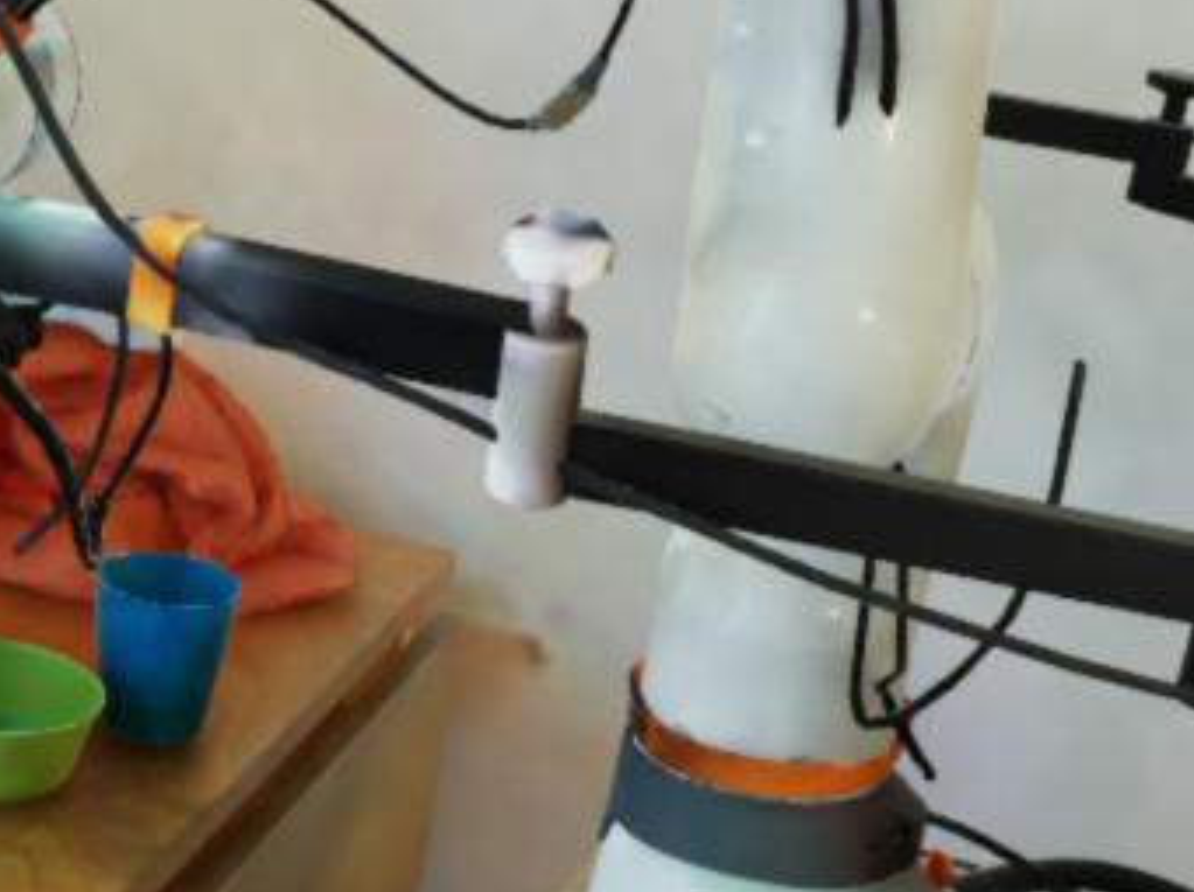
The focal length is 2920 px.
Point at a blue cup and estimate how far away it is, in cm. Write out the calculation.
Position in the image: (169, 655)
Edge pixels: (168, 552), (168, 745)
Span in pixels = 745 − 552 = 193 px
Physical span ≈ 10.6 cm
Depth = focal length × physical span ÷ span in pixels = 2920 × 10.6 ÷ 193 = 160.4 cm
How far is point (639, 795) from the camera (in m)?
1.234
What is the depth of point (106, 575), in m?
1.535
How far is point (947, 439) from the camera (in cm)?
121.1
